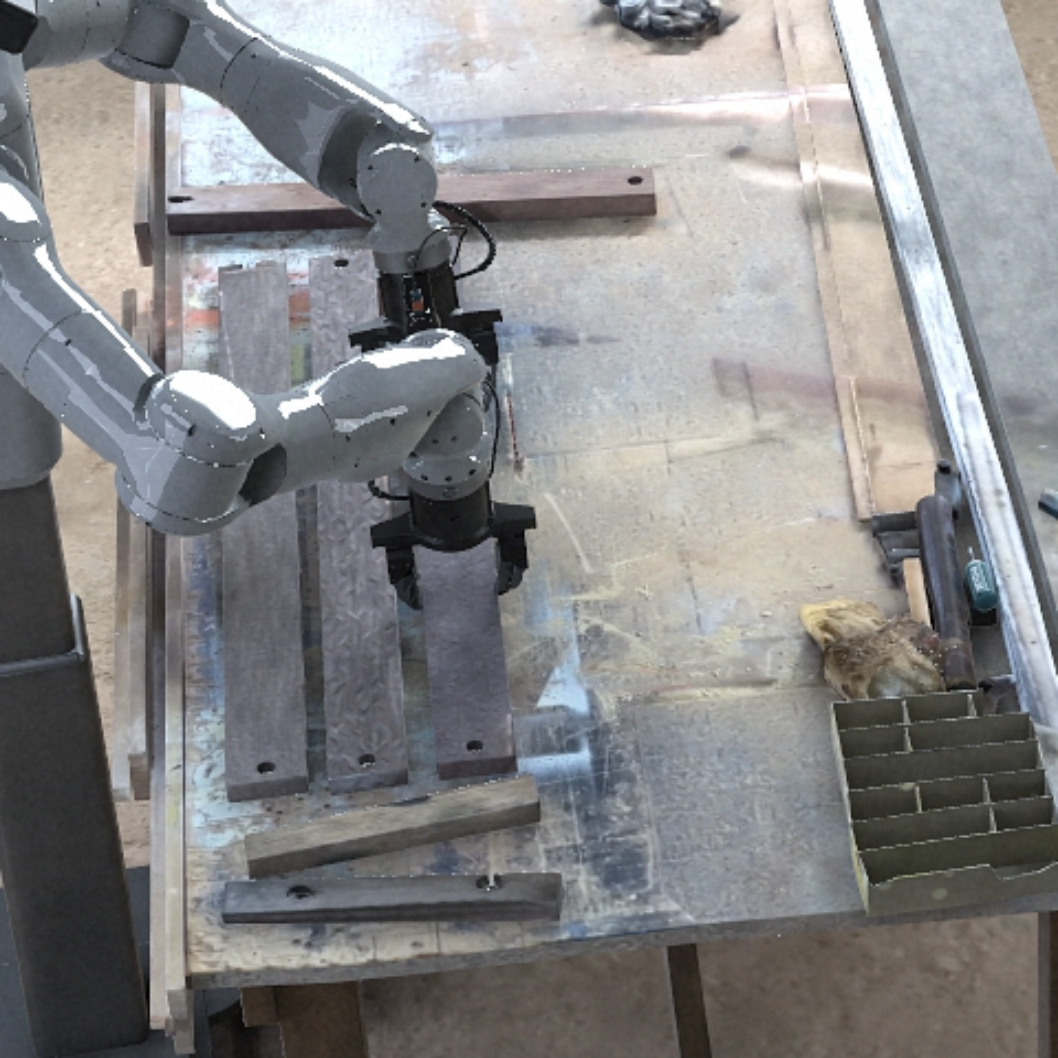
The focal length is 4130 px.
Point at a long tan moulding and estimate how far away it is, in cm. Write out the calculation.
Location: (887, 472)
Endpoints: (815, 262), (887, 249)
Span in pixels = √((887 - 815)² + (262 - 249)²) = 73 px
True span ≈ 7.5 cm
Depth = focal length · true span / span in pixels = 4130 · 7.5 / 73 = 424.3 cm
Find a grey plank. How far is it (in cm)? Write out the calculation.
Location: (250, 761)
Endpoints: (222, 647), (303, 646)
Span in pixels = √((303 - 222)² + (647 - 646)²) = 81 px
True span ≈ 7.5 cm
Depth = focal length · true span / span in pixels = 4130 · 7.5 / 81 = 382.4 cm
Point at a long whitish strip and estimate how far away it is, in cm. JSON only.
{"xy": [968, 446], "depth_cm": 389.8}
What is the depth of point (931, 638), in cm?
363.3
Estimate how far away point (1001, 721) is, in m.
3.543
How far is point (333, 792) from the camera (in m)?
3.602
